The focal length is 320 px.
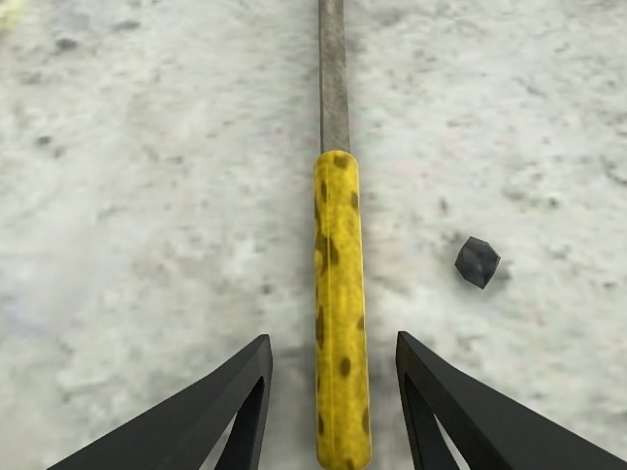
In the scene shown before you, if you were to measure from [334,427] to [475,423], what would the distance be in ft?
0.17

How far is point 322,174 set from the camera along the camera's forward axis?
0.12 m

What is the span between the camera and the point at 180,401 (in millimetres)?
64

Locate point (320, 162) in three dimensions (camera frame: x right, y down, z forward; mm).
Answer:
(4, -26, 128)

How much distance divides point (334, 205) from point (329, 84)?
0.196 feet

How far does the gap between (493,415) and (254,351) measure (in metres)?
0.07

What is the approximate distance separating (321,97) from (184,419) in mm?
128

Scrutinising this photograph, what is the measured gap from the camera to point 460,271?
119mm

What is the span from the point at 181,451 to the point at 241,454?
0.04 meters

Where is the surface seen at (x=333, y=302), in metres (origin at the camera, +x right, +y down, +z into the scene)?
(0.007, 0.023, 0.104)

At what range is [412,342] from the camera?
0.09m

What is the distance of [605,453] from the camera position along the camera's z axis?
3.9 cm

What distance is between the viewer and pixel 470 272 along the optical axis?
116 mm

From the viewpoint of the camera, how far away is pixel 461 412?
0.05 metres

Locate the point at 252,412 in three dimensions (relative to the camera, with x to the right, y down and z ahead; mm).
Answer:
(-18, 55, 93)

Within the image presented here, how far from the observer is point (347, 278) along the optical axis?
10.7cm

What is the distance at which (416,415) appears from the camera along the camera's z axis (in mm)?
87
